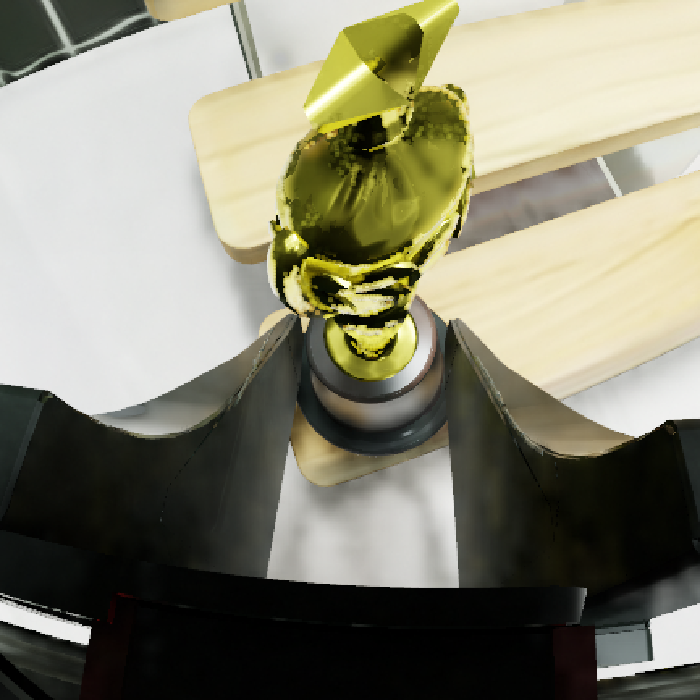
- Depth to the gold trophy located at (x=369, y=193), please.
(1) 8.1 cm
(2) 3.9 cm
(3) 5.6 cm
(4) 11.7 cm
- (3)
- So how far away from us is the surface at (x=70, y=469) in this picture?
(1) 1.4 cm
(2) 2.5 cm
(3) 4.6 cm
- (3)
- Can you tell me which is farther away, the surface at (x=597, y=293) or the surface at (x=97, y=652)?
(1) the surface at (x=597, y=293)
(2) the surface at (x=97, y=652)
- (1)
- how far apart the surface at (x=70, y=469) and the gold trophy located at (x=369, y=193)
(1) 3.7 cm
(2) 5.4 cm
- (1)
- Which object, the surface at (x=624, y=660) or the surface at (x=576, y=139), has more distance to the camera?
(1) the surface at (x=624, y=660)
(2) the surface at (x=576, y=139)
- (2)
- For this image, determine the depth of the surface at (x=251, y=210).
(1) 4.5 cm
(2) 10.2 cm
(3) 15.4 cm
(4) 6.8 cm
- (3)
